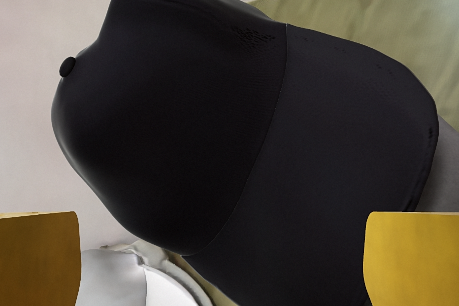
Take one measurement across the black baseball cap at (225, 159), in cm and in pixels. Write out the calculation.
Real span ≈ 16.2 cm
Endpoints: (175, 253), (297, 26)
Span in the image = √((297 − 175)² + (253 − 26)²) = 258 px
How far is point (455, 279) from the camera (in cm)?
5.2
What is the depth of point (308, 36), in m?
0.248
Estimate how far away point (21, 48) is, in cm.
51.9
